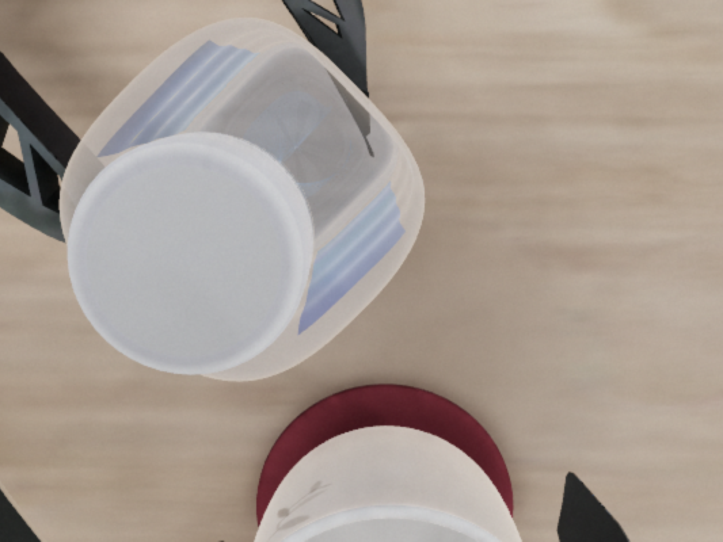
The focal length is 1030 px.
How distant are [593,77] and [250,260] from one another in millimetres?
242

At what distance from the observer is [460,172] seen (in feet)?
1.175

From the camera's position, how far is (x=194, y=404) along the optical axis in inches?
14.76

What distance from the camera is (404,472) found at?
297 millimetres

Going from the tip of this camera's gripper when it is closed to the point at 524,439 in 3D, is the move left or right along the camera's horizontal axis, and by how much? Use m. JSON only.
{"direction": "right", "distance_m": 0.055}

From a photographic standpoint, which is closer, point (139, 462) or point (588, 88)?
point (588, 88)

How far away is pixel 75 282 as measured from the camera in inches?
5.50

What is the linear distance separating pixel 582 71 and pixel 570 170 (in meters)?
0.034

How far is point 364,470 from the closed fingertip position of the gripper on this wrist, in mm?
178

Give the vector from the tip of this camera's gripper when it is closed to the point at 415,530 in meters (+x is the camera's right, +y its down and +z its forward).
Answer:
(0.016, 0.062, 0.248)

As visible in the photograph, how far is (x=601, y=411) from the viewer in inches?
14.72

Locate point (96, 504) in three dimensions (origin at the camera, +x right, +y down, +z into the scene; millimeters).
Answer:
(-98, 86, 382)

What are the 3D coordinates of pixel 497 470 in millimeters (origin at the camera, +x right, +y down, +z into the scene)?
(49, 73, 375)

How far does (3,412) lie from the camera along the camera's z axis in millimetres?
376

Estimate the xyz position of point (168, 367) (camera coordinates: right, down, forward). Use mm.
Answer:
(-26, 13, 142)

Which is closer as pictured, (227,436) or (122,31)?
(122,31)

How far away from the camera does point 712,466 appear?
1.239 ft

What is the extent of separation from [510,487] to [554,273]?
3.15 inches

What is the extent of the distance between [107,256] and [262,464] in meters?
0.251

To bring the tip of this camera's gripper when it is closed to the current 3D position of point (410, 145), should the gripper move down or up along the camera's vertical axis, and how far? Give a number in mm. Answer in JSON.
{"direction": "up", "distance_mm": 75}

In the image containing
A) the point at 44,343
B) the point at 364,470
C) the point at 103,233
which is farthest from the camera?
the point at 44,343

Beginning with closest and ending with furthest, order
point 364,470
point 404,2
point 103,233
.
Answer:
point 103,233 < point 364,470 < point 404,2

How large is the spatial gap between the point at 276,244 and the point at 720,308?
0.879ft

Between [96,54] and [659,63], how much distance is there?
0.191 meters

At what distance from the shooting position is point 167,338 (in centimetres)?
14.0

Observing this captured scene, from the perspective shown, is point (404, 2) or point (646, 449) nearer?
point (404, 2)

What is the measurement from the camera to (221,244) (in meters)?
0.138
